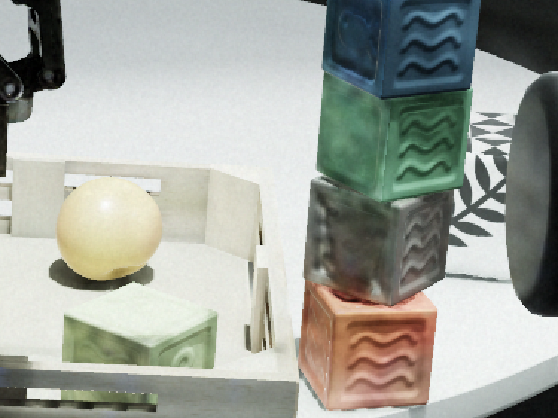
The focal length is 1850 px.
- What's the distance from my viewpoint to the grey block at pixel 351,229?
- about 910mm
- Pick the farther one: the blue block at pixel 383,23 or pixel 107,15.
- pixel 107,15
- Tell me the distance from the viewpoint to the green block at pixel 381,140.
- about 879mm
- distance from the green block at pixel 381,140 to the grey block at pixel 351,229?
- about 54mm
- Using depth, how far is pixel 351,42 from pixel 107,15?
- about 760mm
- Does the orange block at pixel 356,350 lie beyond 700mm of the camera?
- yes
